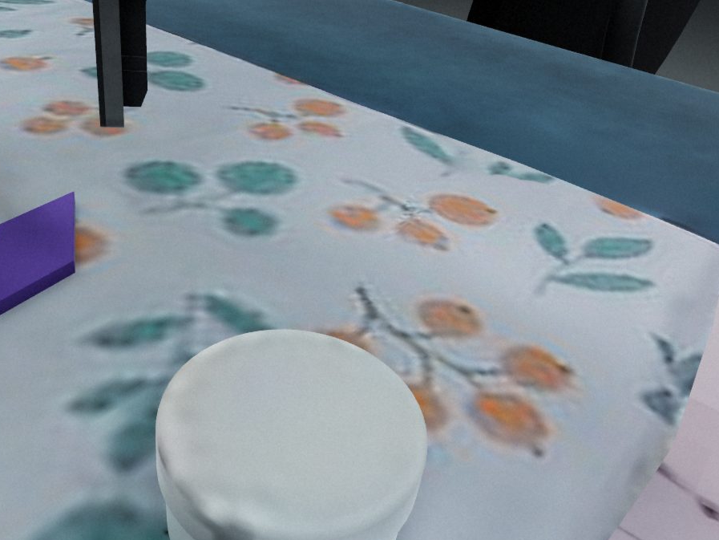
Q: Need depth of the pale round jar at (293, 443) from the camera. In meters, please. Use a full sentence.
A: Seen from the camera, the pale round jar at (293, 443) lies at a depth of 0.130 metres.
Q: Does the gap between the lens and pixel (364, 470) exceed 0.3 metres? Write 1 for yes and 0 for no.
A: 0
Q: Please report the distance between the lens and pixel (640, 39). In meters, please. Use a full sentence.
A: The camera's distance to pixel (640, 39) comes out to 0.868 metres.
Q: Say the depth of pixel (194, 518). In meters, please. Use a full sentence.
A: From where the picture was taken, pixel (194, 518) is about 0.120 metres away.
